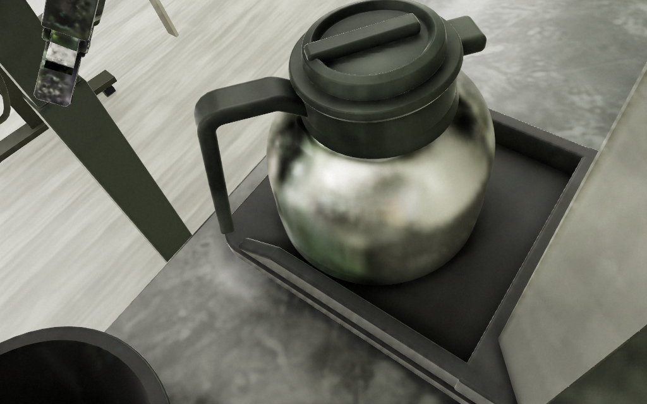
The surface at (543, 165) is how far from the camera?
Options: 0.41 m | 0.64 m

0.41 m

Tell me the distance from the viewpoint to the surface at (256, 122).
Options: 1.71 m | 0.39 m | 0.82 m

1.71 m

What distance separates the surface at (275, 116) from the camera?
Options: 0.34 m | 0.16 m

0.34 m

